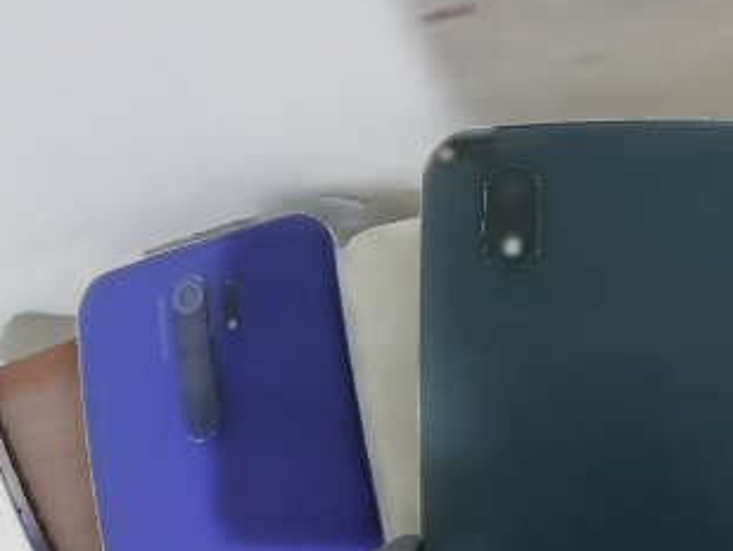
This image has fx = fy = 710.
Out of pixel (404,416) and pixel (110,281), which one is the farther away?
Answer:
Pixel (110,281) is more distant.
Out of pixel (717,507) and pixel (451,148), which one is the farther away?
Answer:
Pixel (451,148) is more distant.
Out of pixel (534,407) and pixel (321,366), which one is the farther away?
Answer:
Pixel (321,366) is more distant.
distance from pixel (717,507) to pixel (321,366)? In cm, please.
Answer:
About 9.4 cm.
